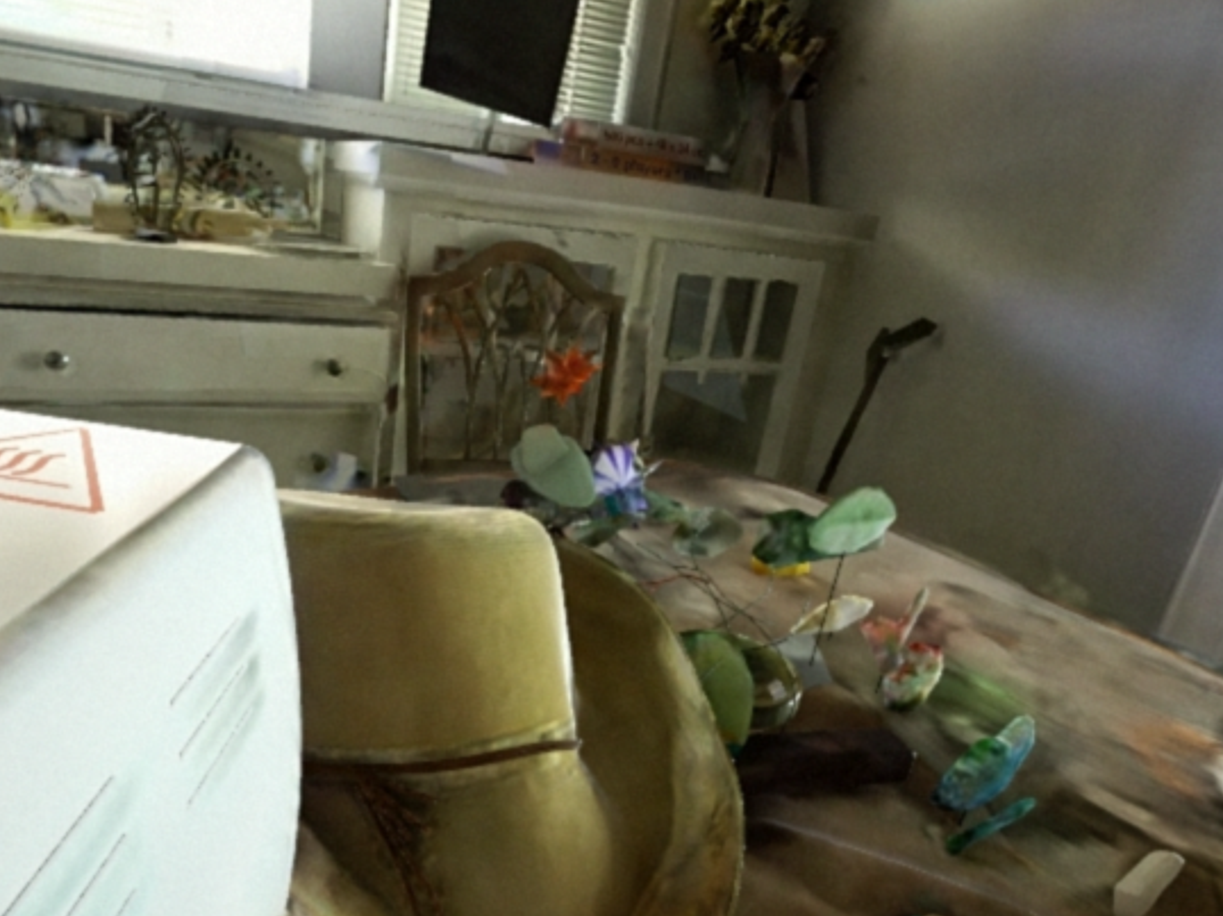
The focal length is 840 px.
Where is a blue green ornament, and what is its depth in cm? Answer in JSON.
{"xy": [980, 778], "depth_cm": 37.9}
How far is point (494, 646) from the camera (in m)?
0.291
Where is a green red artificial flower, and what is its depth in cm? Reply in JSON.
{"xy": [905, 692], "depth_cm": 47.2}
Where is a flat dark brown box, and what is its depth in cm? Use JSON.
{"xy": [833, 753], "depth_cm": 41.2}
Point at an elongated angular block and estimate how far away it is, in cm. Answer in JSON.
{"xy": [1126, 903], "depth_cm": 34.8}
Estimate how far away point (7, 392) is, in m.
1.326
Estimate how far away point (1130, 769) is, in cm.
46.3
